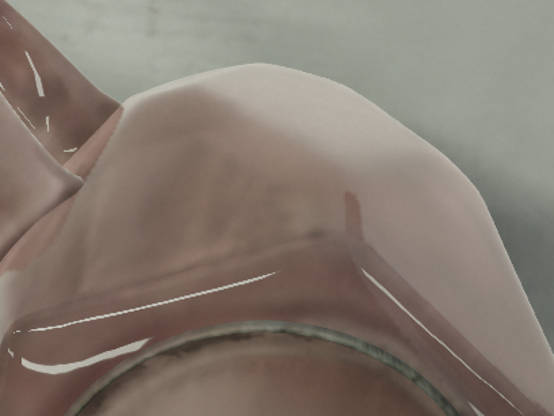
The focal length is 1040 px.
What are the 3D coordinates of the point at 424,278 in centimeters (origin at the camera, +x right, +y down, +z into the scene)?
(1.5, 0.7, 10.2)

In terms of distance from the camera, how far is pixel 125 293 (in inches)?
3.81

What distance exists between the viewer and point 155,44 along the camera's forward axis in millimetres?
254

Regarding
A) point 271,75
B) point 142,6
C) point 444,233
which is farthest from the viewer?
point 142,6

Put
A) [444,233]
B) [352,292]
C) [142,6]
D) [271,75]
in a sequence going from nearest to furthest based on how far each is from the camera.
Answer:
[352,292]
[444,233]
[271,75]
[142,6]

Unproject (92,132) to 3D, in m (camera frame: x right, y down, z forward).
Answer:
(-0.032, -0.013, 0.180)

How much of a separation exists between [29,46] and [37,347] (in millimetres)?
98

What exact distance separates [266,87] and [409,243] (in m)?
0.060

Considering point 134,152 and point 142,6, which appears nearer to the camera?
point 134,152

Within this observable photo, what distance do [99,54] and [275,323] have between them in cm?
17.0

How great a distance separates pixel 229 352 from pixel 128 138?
4.1 centimetres

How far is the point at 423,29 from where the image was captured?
0.836ft

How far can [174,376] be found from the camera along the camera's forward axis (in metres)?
0.098

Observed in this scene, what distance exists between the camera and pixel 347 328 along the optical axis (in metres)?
0.097

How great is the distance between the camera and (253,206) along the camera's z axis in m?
0.104

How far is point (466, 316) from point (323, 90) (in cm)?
8.2

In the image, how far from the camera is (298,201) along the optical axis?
0.103 metres

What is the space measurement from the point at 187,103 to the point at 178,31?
0.123 meters

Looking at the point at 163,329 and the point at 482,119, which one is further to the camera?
the point at 482,119

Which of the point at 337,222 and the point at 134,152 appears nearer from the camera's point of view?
the point at 337,222

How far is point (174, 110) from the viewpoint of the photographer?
0.133 meters

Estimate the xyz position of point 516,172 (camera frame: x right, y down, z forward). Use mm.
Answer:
(60, -9, 259)

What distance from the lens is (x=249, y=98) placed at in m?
0.141
